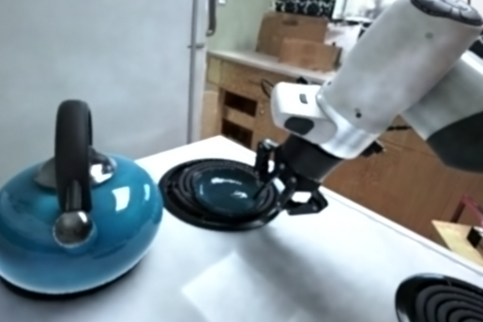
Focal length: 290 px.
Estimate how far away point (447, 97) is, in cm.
29.5
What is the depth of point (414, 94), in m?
0.273
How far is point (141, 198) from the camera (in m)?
0.340
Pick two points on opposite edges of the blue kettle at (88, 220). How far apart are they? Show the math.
True span: about 17.6 cm
Opposite edges: (20, 171), (140, 258)
Apparent span = sqrt((140 - 20)^2 + (258 - 171)^2) = 148 px
